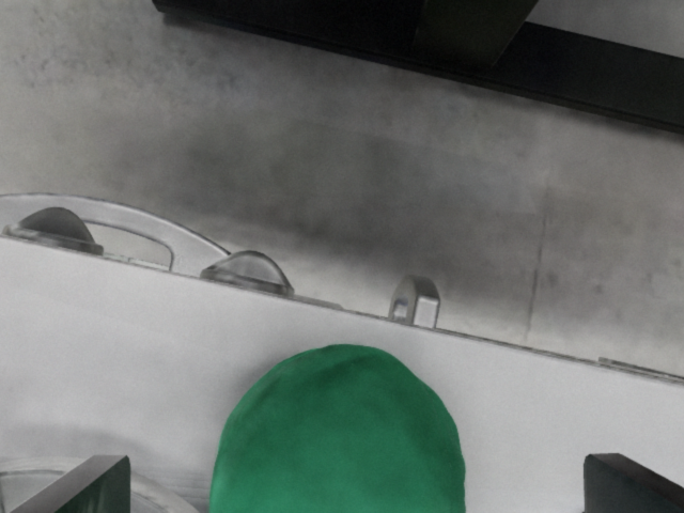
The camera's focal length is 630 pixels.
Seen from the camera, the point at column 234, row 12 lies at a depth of 61.7 centimetres.
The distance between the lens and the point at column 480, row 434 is 18.9 centimetres.
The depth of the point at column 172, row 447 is 18.7 centimetres.
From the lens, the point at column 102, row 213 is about 30.4 centimetres away.
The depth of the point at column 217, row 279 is 22.3 centimetres.
